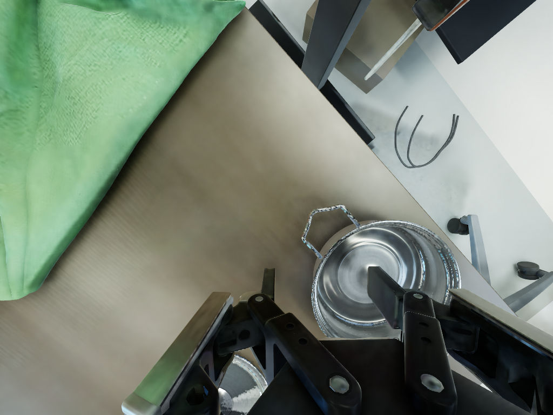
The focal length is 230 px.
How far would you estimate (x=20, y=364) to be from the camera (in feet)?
0.624

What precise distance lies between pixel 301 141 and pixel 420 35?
0.996 metres

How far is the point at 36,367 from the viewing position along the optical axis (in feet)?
0.626

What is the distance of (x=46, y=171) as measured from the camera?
0.153 m

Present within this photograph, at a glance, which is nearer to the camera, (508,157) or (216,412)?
(216,412)

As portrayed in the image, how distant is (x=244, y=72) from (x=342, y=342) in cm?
16.8

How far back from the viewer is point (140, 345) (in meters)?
0.189

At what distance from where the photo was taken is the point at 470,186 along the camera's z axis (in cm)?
89.9

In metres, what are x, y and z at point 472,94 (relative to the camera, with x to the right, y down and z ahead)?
(0.727, -0.420, 0.850)

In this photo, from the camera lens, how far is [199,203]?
0.565 ft

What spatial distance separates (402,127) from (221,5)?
2.976 ft

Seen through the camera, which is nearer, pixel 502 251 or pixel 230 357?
pixel 230 357

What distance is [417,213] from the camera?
0.575 feet

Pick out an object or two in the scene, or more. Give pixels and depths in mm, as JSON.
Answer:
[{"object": "grey office chair", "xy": [528, 292], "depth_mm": 816}]

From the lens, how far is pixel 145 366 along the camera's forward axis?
0.192m

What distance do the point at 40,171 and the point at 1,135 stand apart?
26mm

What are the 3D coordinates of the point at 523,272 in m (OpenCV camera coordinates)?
(0.988, 0.258, 0.916)

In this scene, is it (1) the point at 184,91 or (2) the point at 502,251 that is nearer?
(1) the point at 184,91
